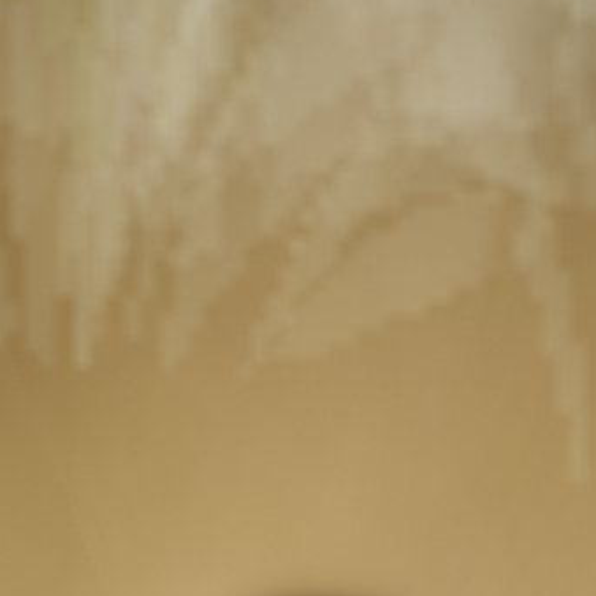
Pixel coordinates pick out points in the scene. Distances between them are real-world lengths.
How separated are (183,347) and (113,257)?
1.7 cm

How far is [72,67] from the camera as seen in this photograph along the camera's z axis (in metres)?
0.075

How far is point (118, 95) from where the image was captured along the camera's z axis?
0.259ft

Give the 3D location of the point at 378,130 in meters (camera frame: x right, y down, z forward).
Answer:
(0.009, -0.018, 0.090)

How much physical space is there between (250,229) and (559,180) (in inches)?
1.33

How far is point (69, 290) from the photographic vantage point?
84 mm

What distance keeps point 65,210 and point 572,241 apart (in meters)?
0.053

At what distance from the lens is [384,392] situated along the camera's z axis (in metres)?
0.110

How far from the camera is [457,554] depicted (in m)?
0.120

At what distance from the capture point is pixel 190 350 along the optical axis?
0.327ft

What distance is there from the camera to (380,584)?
131 millimetres

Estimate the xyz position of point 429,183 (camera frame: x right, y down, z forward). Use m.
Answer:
(0.015, -0.013, 0.092)

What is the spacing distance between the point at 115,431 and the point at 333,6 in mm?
54

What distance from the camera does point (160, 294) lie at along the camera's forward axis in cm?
9.3

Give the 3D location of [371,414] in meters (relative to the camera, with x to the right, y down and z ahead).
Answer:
(0.010, 0.016, 0.112)

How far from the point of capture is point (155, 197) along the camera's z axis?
8.7 centimetres

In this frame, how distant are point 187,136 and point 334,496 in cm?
6.2
